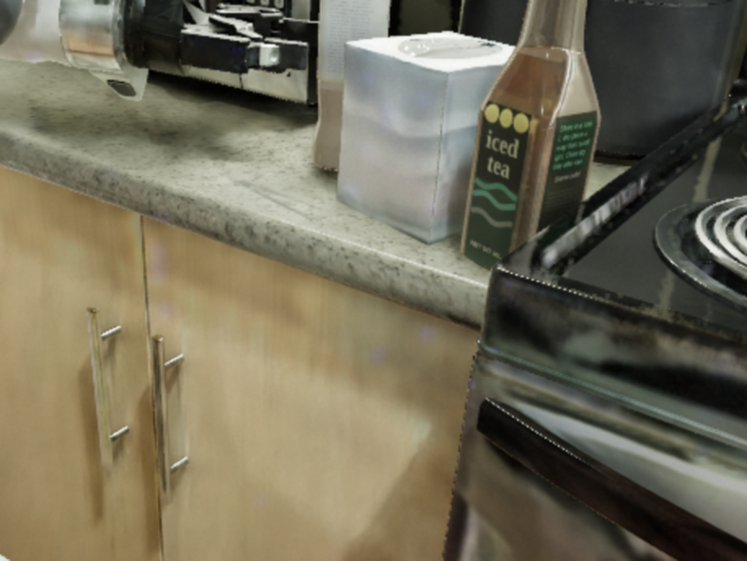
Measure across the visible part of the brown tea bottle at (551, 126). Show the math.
Physical span ~ 8.1 cm
Edge pixels: (478, 116), (598, 133)
Span in pixels = sqrt((598 - 478)**2 + (133 - 116)**2) = 121 px
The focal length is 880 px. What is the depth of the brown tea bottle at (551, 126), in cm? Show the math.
Distance from the camera = focal length * physical span / span in pixels = 880 * 8.1 / 121 = 58.9 cm
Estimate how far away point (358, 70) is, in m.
0.681
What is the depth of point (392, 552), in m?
0.811
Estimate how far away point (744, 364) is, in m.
0.424
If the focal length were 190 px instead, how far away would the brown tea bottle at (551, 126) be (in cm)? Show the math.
Distance from the camera = focal length * physical span / span in pixels = 190 * 8.1 / 121 = 12.7 cm
